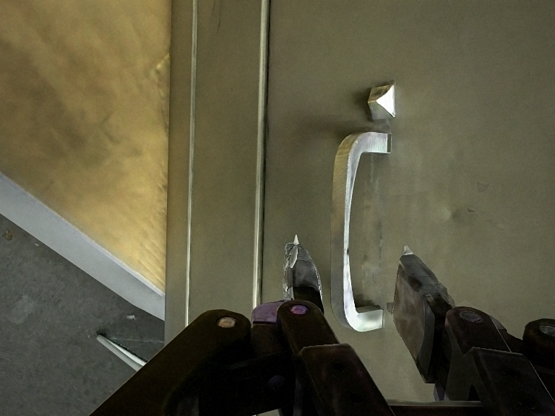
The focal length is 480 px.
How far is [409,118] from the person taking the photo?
0.225 m

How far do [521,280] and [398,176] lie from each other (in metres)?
0.071

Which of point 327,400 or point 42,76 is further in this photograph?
point 42,76

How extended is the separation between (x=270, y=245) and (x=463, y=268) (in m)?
0.130

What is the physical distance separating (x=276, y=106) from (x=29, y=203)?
422 mm

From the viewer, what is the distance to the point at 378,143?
228 millimetres

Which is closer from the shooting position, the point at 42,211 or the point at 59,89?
the point at 59,89

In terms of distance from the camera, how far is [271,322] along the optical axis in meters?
0.127

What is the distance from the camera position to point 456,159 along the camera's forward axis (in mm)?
207

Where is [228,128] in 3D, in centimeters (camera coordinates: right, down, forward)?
(-3.4, -5.5, 33.4)

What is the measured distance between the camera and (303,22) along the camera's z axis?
0.918ft

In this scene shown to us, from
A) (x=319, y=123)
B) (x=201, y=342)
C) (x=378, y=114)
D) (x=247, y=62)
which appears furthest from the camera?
(x=247, y=62)

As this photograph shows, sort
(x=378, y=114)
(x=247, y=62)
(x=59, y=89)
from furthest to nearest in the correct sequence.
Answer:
(x=59, y=89), (x=247, y=62), (x=378, y=114)

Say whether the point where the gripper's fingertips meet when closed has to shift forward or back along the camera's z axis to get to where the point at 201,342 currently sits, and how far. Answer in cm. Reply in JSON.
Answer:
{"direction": "back", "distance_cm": 6.4}

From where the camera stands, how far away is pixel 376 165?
24.0 centimetres

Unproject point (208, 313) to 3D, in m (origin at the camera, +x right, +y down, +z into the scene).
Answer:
(-0.017, 0.026, 0.119)

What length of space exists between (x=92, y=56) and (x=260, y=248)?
195mm

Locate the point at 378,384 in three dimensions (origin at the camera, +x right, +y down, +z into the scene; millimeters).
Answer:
(51, 89, 241)

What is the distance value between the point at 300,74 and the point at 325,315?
141mm

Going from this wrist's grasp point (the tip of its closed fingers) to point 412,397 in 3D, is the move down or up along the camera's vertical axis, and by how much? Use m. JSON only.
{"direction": "down", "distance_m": 0.063}

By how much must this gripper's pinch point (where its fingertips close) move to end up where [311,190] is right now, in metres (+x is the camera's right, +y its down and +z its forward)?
(-0.007, -0.037, 0.106)

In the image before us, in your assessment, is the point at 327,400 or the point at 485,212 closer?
the point at 327,400

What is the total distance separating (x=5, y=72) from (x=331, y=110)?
224mm

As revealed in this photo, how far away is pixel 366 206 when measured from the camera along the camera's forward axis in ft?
0.806

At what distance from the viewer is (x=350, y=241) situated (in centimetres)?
25.4

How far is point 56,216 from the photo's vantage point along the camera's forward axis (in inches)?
14.03

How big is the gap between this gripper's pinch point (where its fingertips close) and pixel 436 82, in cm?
10.4
